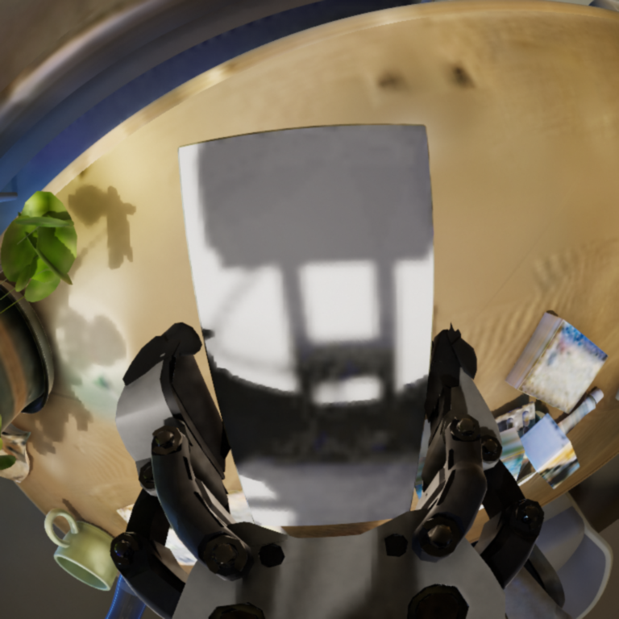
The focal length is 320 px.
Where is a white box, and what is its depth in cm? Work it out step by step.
Position in the image: (338, 338)
Edge pixels: (202, 335), (433, 316)
Apparent size = √((433 - 202)² + (335 - 316)²) = 232 px
Physical size ≈ 7.5 cm
Distance = focal length · physical size / apparent size = 320 · 7.5 / 232 = 10.3 cm
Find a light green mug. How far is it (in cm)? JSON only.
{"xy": [97, 571], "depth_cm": 27.7}
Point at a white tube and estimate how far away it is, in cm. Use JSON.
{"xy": [590, 403], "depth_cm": 25.4}
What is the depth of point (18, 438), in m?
0.275
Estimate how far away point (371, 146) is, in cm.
8.3
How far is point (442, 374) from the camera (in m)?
0.100
